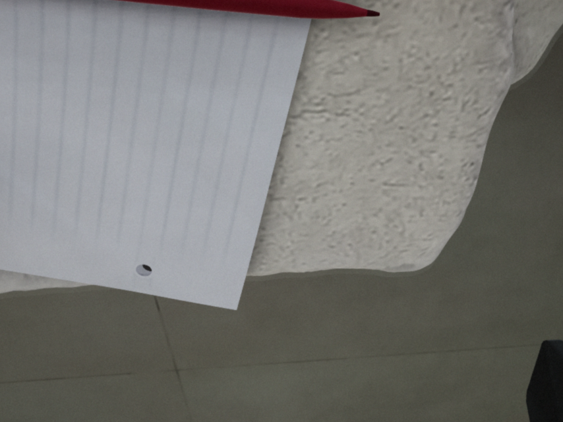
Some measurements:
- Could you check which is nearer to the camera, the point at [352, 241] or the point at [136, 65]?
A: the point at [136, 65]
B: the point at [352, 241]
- A
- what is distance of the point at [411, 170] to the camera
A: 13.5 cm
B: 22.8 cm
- B
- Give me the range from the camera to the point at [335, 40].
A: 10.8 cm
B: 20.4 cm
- B
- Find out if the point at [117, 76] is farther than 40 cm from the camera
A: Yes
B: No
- B
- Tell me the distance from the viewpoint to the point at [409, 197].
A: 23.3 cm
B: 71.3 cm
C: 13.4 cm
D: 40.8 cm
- A
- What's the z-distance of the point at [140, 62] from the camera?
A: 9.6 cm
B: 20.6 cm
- B
